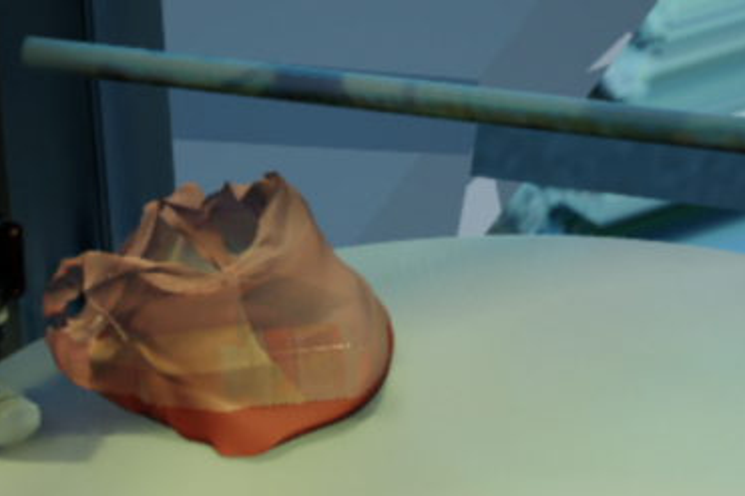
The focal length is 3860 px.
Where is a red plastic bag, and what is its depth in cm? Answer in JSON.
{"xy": [177, 322], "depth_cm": 271.3}
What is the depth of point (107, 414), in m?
2.802
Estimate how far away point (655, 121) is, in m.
3.547
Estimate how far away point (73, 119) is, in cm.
391.2
